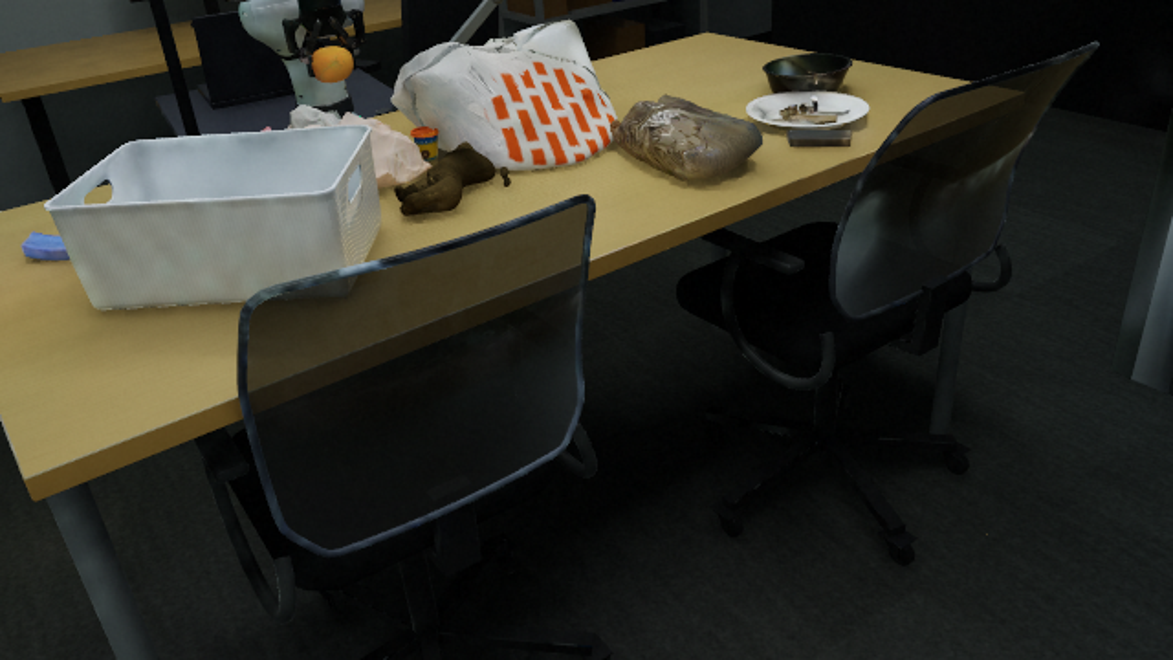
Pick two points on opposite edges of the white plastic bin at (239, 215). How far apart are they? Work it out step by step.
Physical span ~ 42.9 cm
Opposite edges: (57, 230), (381, 207)
Span in the image = sqrt((381 - 57)**2 + (230 - 207)**2) = 325 px
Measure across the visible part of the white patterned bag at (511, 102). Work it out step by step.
Physical span ~ 36.4 cm
Opposite edges: (414, 122), (599, 85)
Span in the image = sqrt((599 - 414)**2 + (122 - 85)**2) = 189 px
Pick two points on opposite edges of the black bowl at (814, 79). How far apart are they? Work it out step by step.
Physical span ~ 15.8 cm
Opposite edges: (766, 74), (846, 71)
Span in the image = sqrt((846 - 766)**2 + (74 - 71)**2) = 80 px
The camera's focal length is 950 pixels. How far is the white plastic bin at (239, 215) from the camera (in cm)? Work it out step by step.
Depth = focal length * physical span / span in the image = 950 * 42.9 / 325 = 125.4 cm
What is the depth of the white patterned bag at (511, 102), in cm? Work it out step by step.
Depth = focal length * physical span / span in the image = 950 * 36.4 / 189 = 183.0 cm
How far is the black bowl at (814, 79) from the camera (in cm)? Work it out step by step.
Depth = focal length * physical span / span in the image = 950 * 15.8 / 80 = 187.6 cm
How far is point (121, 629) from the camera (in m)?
1.16
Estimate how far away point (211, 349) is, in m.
1.19
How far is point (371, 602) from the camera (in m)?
1.82
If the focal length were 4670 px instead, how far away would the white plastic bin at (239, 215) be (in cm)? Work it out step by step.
Depth = focal length * physical span / span in the image = 4670 * 42.9 / 325 = 616.4 cm
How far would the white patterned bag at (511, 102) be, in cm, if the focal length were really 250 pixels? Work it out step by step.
Depth = focal length * physical span / span in the image = 250 * 36.4 / 189 = 48.1 cm
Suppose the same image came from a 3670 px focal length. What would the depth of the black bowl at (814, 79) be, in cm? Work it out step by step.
Depth = focal length * physical span / span in the image = 3670 * 15.8 / 80 = 724.8 cm
